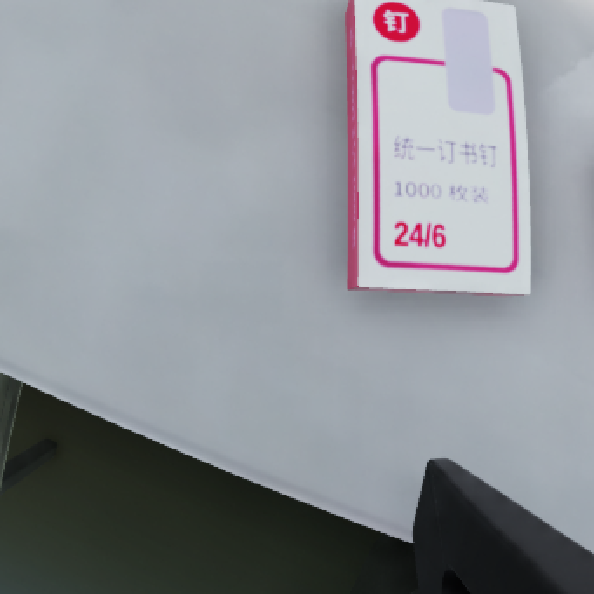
Of the point at x=495, y=504 and the point at x=469, y=255, which one is farther from the camera?
The point at x=469, y=255.
Compute the depth of the point at x=384, y=63 in camera coordinates. In centimeters, please. A rough figure will do.
Approximately 12 cm.
What's the distance to the staple box located at x=425, y=101 from the camera position? In centimeters, please. A rough figure will do.
Approximately 13 cm.
how far away is the staple box located at x=425, y=101 from the point at x=469, y=255
In centimeters, please. A rough figure will do.
Approximately 3 cm.
distance camera the point at x=486, y=248
In centimeters, please. A rough figure will do.
Approximately 12 cm.
I'd like the distance from the camera to the point at x=446, y=211. In centimeters, please. A rough figure will do.
Approximately 12 cm.
I want to know how far the point at x=452, y=213 is from the camera. In centimeters, please. A rough figure will do.
Approximately 12 cm.
